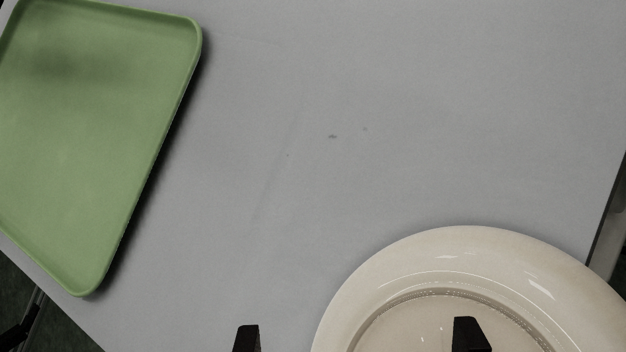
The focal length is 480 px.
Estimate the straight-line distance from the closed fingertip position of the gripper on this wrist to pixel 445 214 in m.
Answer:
0.121

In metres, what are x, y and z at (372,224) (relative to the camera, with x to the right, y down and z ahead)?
(0.036, 0.030, 0.293)

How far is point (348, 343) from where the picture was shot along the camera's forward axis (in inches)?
9.75

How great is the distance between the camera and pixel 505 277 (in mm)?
221

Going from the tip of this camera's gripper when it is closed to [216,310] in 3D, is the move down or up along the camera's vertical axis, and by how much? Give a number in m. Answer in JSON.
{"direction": "down", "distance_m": 0.035}

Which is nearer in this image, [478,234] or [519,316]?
[519,316]

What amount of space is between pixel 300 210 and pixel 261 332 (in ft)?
0.275

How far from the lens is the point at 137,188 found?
0.414m

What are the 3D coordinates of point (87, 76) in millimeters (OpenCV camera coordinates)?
(-235, -104, 502)

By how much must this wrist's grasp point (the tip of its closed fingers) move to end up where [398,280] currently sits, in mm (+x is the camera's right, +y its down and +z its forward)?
(28, -7, 72)

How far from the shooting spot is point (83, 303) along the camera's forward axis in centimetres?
42.0

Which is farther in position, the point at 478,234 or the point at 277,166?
the point at 277,166

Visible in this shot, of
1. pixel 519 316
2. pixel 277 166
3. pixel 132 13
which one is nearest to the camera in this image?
pixel 519 316

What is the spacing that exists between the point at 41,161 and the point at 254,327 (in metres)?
0.434

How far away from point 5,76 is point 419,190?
1.865ft

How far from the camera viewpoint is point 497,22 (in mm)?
284

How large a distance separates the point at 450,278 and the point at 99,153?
0.358 metres

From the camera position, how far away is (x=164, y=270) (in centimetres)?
37.8

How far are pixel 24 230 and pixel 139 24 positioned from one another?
0.785 ft

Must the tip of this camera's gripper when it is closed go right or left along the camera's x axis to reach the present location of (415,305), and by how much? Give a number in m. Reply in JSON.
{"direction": "right", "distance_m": 0.034}

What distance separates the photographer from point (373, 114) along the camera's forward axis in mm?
313

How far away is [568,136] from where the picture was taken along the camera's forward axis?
0.247m

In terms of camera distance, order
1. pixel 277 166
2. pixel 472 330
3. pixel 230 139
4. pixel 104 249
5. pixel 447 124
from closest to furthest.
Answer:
1. pixel 472 330
2. pixel 447 124
3. pixel 277 166
4. pixel 230 139
5. pixel 104 249

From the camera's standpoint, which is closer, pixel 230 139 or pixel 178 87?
pixel 230 139

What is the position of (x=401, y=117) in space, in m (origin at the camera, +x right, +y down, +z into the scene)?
(0.055, -0.037, 0.302)

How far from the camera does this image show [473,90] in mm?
281

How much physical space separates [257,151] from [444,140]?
5.52 inches
